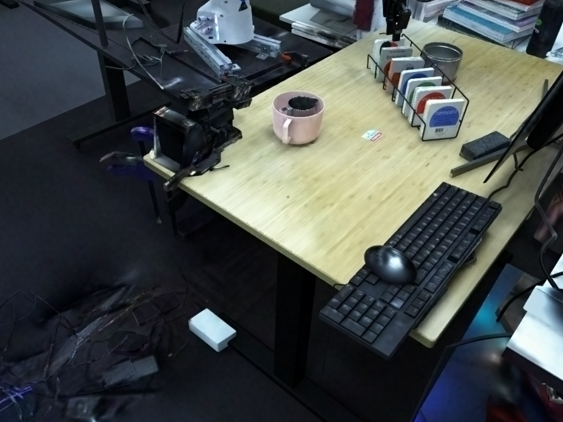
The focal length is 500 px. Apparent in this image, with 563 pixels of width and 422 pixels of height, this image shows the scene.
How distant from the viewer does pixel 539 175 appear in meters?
1.163

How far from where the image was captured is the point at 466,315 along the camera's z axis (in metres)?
1.783

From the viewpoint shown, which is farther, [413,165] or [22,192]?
[22,192]

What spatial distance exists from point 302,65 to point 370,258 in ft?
3.240

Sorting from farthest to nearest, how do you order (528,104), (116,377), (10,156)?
(10,156)
(116,377)
(528,104)

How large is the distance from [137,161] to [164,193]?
101.7 centimetres

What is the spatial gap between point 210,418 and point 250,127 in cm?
86.6

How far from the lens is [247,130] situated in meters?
1.266

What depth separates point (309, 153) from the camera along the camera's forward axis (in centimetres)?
120.1

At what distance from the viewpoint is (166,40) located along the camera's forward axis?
1708 mm

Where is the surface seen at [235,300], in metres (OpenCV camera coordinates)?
(-0.167, 0.322, 1.803)

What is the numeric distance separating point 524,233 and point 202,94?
62.95 inches

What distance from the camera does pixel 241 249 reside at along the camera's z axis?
6.528 feet

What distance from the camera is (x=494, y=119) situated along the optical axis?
1340 mm

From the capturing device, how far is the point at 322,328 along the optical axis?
5.661 ft

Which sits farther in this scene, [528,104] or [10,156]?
[10,156]

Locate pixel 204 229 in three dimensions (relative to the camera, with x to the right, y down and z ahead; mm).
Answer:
(-318, 76, 2068)
